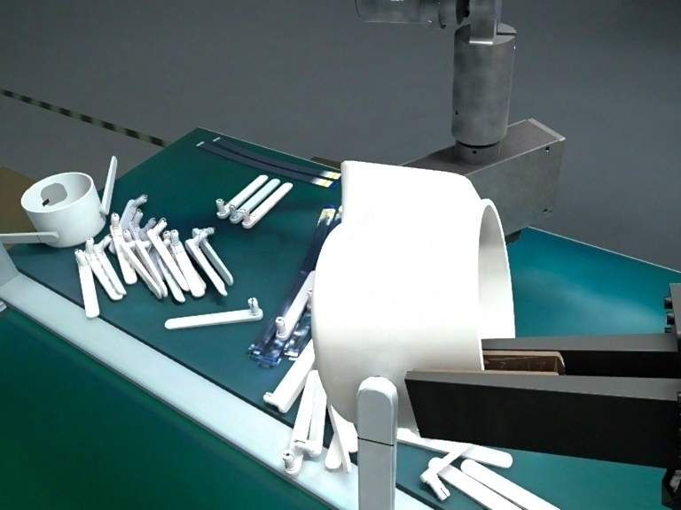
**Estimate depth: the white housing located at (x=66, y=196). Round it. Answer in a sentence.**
Its depth is about 32 in.

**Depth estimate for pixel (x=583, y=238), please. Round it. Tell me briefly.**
Around 70 in.

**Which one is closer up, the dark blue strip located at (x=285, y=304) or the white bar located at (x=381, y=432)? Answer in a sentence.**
The white bar is closest.

